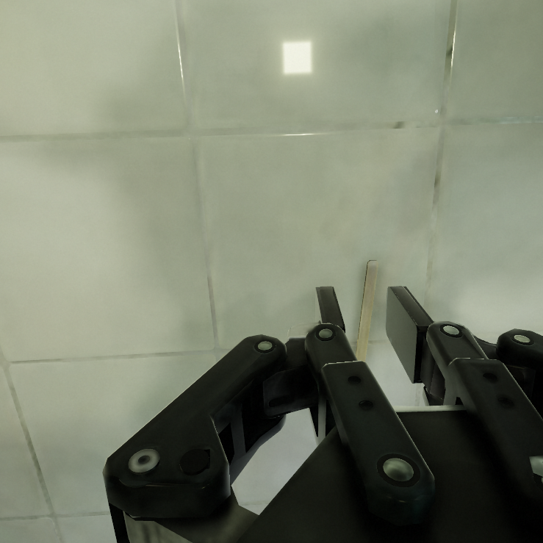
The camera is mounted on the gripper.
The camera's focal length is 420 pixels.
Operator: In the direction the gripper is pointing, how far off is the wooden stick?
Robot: Roughly 37 mm.
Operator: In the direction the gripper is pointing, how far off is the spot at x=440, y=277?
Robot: Roughly 41 mm.
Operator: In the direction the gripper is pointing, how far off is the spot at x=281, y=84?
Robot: Roughly 36 mm.
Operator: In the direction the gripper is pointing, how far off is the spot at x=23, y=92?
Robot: Roughly 34 mm.
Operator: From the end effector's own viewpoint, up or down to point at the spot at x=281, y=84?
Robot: Up.
